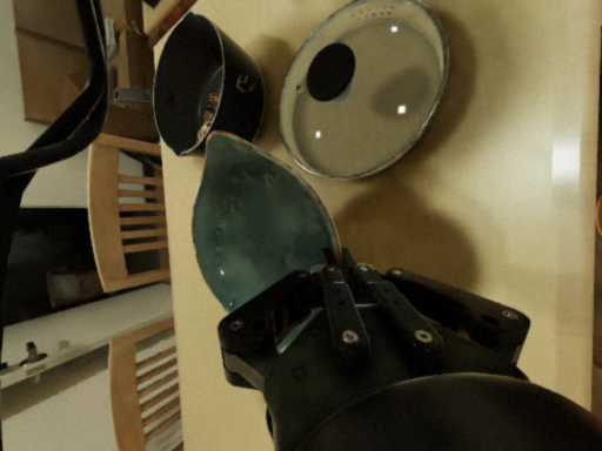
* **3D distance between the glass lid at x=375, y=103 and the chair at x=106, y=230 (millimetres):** 802
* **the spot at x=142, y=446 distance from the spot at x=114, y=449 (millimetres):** 289
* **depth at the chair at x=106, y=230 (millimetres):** 612
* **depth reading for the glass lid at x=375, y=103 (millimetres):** 213
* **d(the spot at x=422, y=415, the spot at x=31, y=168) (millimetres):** 116
